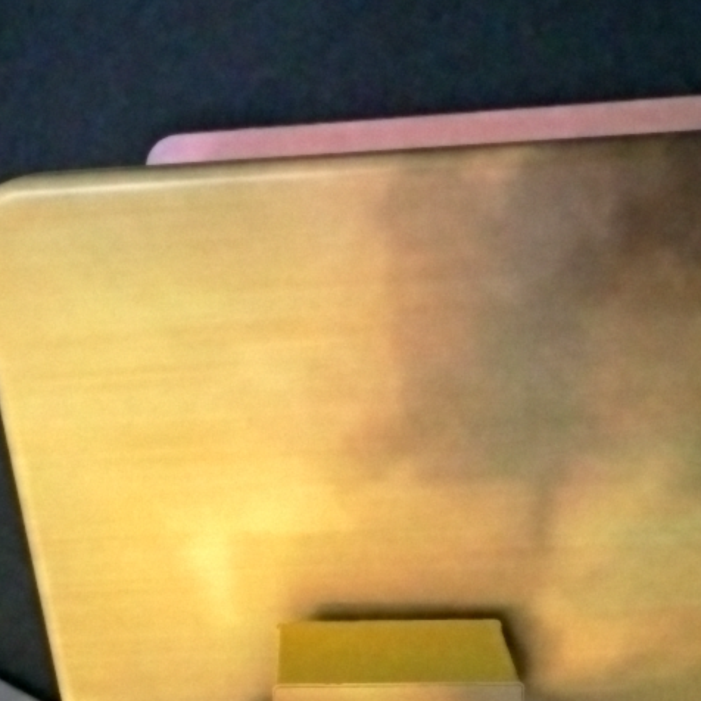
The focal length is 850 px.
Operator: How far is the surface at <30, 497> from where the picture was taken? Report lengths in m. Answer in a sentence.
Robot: It's about 0.095 metres away.
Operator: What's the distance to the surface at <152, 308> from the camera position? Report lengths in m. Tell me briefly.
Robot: Somewhere near 0.090 metres.
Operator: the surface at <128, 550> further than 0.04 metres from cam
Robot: Yes.
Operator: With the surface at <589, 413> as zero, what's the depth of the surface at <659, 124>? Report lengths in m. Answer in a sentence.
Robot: The surface at <659, 124> is farther by 0.089 metres.
